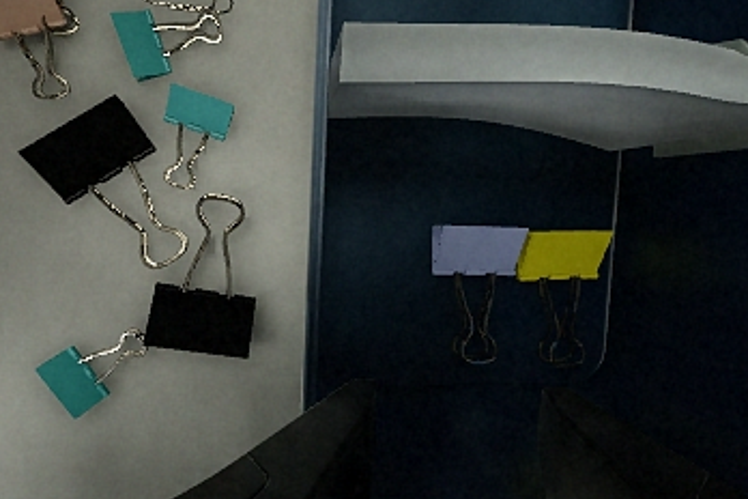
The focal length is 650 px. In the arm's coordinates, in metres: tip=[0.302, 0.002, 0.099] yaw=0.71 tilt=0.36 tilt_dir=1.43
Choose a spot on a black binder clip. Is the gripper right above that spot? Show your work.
Black binder clip: at (224, 321)
Spot straight below the gripper: (338, 311)
Offset right in the image ~ -0.039 m
Offset up in the image ~ -0.003 m
Image right, in the arm's axes = (cos(yaw), sin(yaw)) = (cos(0.71), sin(0.71)) = (0.758, 0.652)
Image up, in the arm's axes = (-sin(yaw), cos(yaw)) = (-0.652, 0.758)
Move = offset right * image right + offset up * image up = -0.039 * (0.758, 0.652) + (-0.003) * (-0.652, 0.758) = (-0.028, -0.028) m
Goal = tip + move = (0.302, 0.002) + (-0.028, -0.028) = (0.274, -0.026) m
Distance to move = sqrt((-0.028)**2 + (-0.028)**2) = 0.040 m
Lined up (within 0.02 m)? 0.040 >= 0.02, so no
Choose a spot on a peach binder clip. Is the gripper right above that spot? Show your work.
Peach binder clip: at (22, 16)
Spot straight below the gripper: (338, 311)
Offset right in the image ~ -0.099 m
Offset up in the image ~ 0.090 m
Image right, in the arm's axes = (cos(yaw), sin(yaw)) = (cos(0.71), sin(0.71)) = (0.758, 0.652)
Image up, in the arm's axes = (-sin(yaw), cos(yaw)) = (-0.652, 0.758)
Move = offset right * image right + offset up * image up = -0.099 * (0.758, 0.652) + 0.090 * (-0.652, 0.758) = (-0.134, 0.004) m
Goal = tip + move = (0.302, 0.002) + (-0.134, 0.004) = (0.168, 0.006) m
Distance to move = sqrt((-0.134)**2 + 0.004**2) = 0.134 m
Lined up (within 0.02 m)? 0.134 >= 0.02, so no
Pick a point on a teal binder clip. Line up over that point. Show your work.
Teal binder clip: at (207, 110)
Spot straight below the gripper: (338, 311)
Offset right in the image ~ -0.045 m
Offset up in the image ~ 0.067 m
Image right, in the arm's axes = (cos(yaw), sin(yaw)) = (cos(0.71), sin(0.71)) = (0.758, 0.652)
Image up, in the arm's axes = (-sin(yaw), cos(yaw)) = (-0.652, 0.758)
Move = offset right * image right + offset up * image up = -0.045 * (0.758, 0.652) + 0.067 * (-0.652, 0.758) = (-0.078, 0.021) m
Goal = tip + move = (0.302, 0.002) + (-0.078, 0.021) = (0.224, 0.023) m
Distance to move = sqrt((-0.078)**2 + 0.021**2) = 0.081 m
Lined up already (within 0.02 m)? 0.081 >= 0.02, so no
